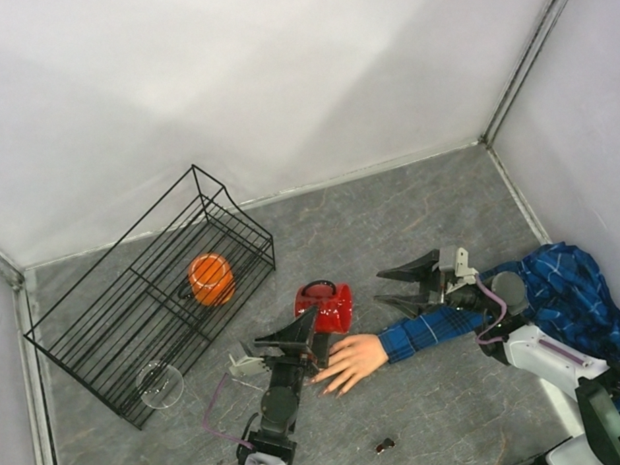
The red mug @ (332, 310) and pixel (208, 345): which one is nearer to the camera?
The red mug @ (332, 310)

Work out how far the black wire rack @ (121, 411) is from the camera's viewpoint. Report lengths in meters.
1.037 m

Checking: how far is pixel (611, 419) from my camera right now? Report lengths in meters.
0.798 m

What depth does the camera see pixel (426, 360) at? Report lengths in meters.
1.261 m

